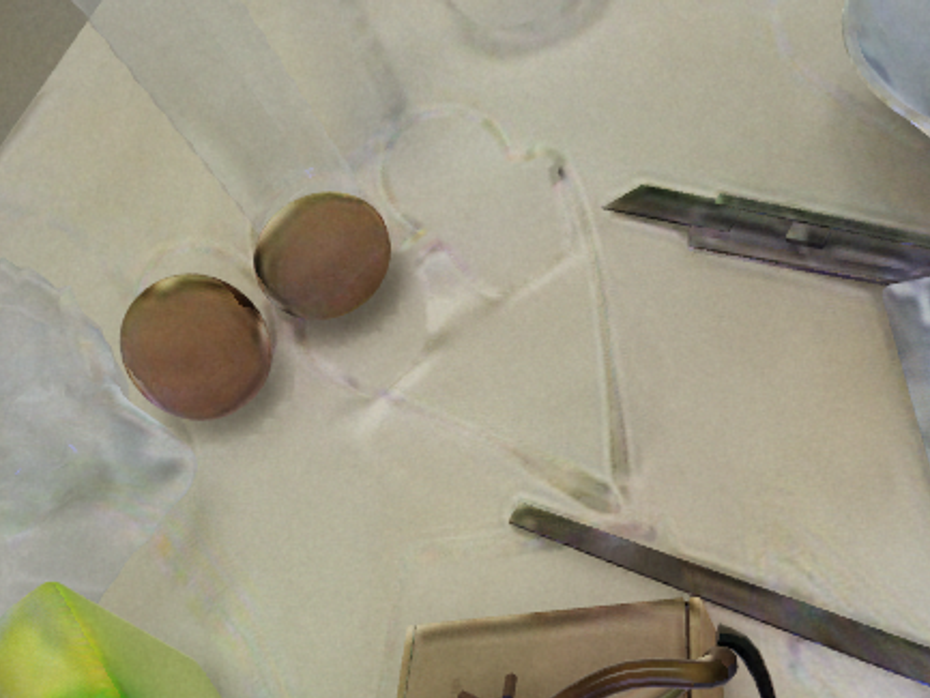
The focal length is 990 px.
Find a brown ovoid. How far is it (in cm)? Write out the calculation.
Pixel: (301, 258)
Edge pixels: (253, 255), (390, 255)
Size in the image = 390 − 253 = 137 px
Actual size ≈ 5.9 cm
Depth = focal length × actual size / size in the image = 990 × 5.9 / 137 = 42.6 cm
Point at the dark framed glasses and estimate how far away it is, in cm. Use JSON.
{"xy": [656, 679], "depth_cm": 23.5}
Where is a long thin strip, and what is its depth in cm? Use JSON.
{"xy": [843, 630], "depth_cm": 30.2}
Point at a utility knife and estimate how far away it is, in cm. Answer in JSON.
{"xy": [840, 239], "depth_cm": 38.8}
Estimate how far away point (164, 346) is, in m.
0.408
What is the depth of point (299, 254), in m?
0.416
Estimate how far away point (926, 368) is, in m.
0.341
